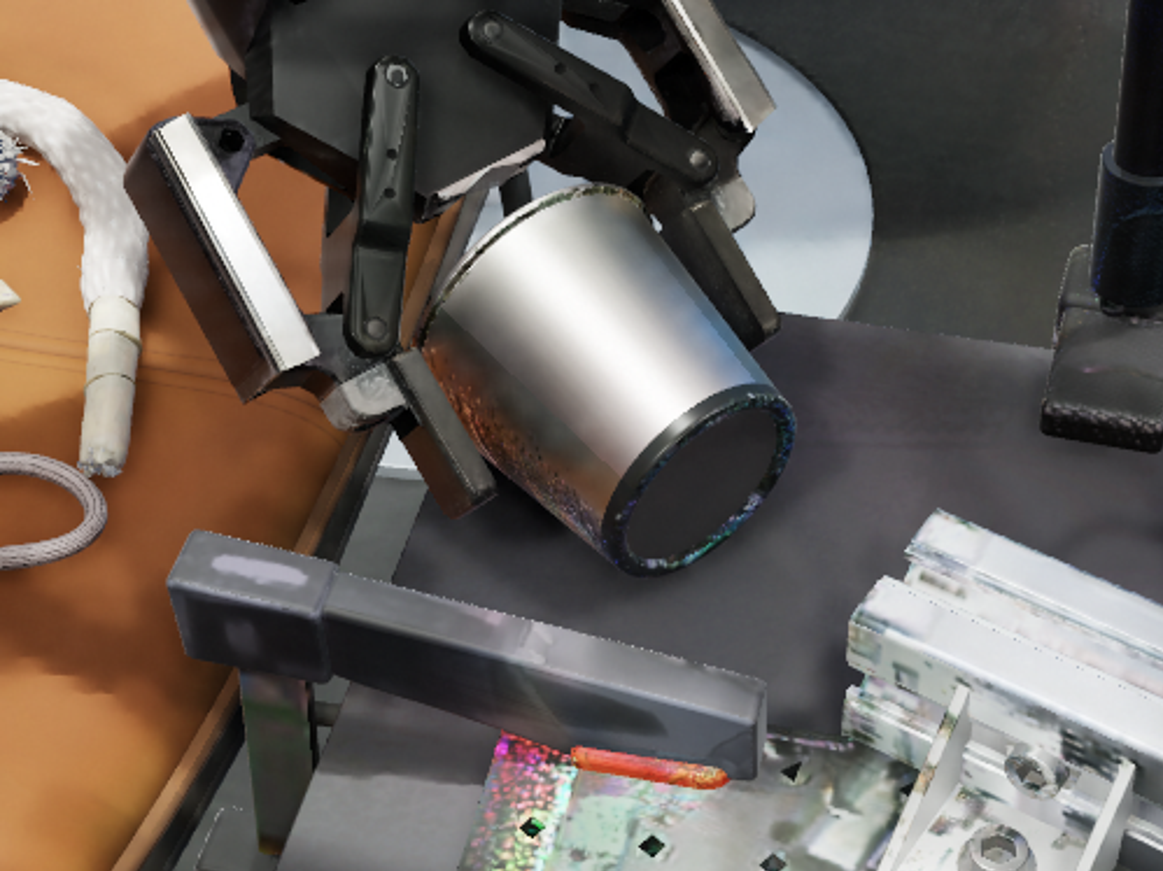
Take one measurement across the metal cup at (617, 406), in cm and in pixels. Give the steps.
Actual size ≈ 9.1 cm
Edges: (489, 228), (719, 546)
Size in pixels = √((719 - 489)² + (546 - 228)²) = 392 px
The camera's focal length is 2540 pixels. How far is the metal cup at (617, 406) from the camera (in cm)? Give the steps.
Distance = focal length × actual size / size in pixels = 2540 × 9.1 / 392 = 59.0 cm
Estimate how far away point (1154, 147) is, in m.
0.61
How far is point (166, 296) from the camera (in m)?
0.75
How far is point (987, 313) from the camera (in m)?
1.83
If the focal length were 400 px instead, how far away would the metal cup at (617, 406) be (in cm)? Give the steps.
Distance = focal length × actual size / size in pixels = 400 × 9.1 / 392 = 9.3 cm
